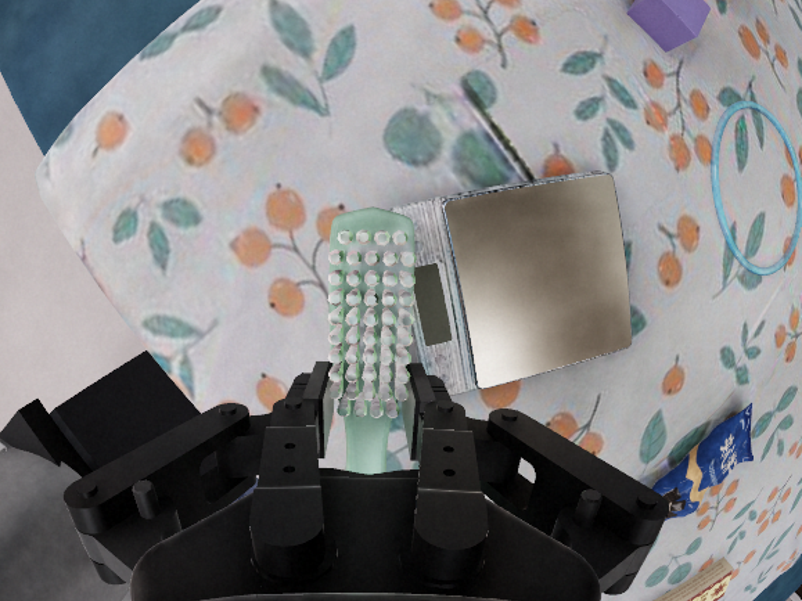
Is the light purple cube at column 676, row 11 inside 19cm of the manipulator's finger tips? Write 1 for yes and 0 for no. 0
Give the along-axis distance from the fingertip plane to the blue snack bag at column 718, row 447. Roughly 1.8in.
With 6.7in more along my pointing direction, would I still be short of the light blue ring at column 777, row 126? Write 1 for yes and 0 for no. 0
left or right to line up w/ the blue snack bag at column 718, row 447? Right for the blue snack bag at column 718, row 447.
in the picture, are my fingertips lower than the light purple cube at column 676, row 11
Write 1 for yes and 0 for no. 1.
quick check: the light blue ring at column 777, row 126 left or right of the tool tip Hmm, right.
